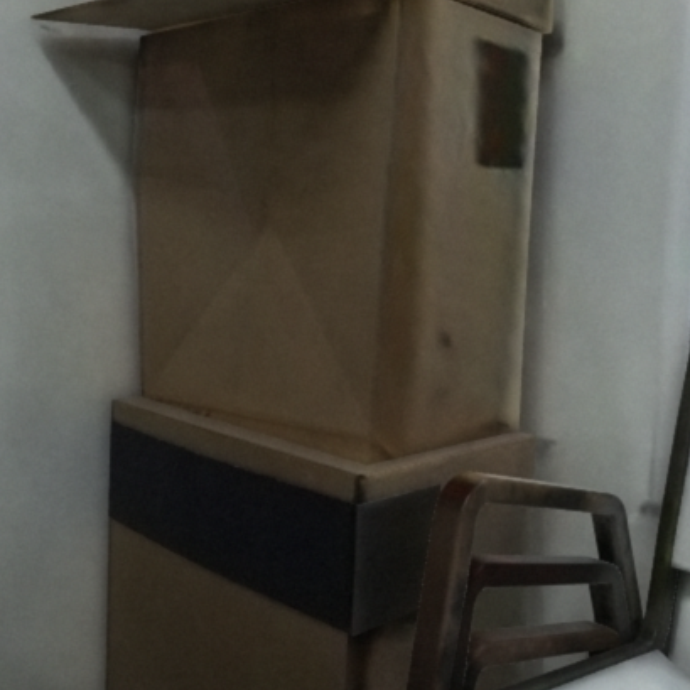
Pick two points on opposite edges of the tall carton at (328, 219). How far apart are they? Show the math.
Physical span ≈ 59.0 cm
Edge pixels: (131, 208), (529, 231)
Span in the image = √((529 - 131)² + (231 - 208)²) = 399 px
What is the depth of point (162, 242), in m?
1.27
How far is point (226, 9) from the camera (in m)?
1.14
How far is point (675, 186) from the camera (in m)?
1.12
